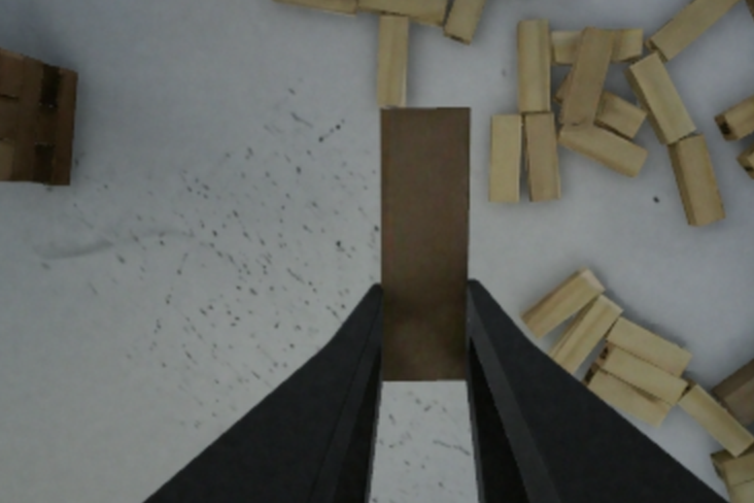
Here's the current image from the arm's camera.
To bring the tool in line with the light block at (691,400), nudge it right.
